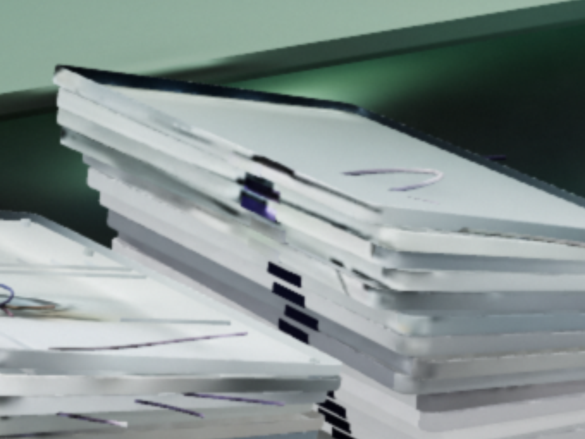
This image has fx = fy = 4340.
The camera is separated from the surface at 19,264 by 2.03m.
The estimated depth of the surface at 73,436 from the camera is 1.85m.
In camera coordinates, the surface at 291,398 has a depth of 1.91m.
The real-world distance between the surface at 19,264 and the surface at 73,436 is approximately 0.20m.
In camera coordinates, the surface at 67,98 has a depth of 2.11m.
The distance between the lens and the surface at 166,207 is 2.08m.
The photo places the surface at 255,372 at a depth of 1.90m.
